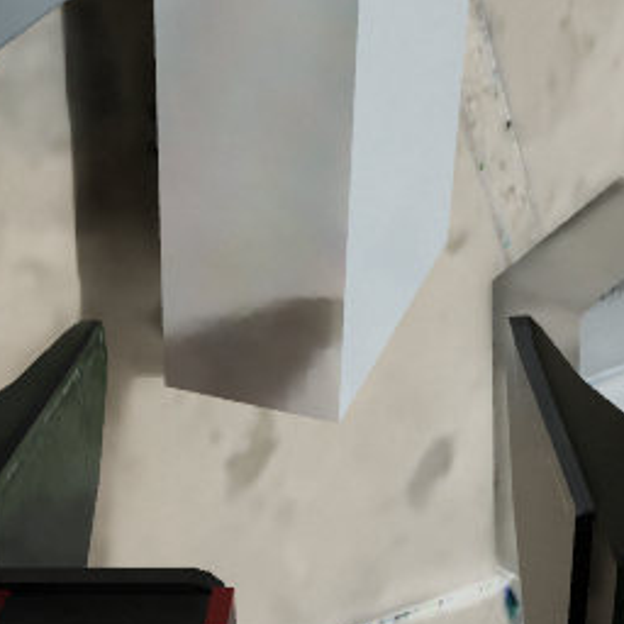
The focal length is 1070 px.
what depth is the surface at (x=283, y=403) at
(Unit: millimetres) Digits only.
285
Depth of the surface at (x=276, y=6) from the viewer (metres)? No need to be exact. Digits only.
0.24
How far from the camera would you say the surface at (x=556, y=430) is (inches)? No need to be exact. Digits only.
7
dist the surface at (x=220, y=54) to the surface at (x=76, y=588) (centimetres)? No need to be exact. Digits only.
14
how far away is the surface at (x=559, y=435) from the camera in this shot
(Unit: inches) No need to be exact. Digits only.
7
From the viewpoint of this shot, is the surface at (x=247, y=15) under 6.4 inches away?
no
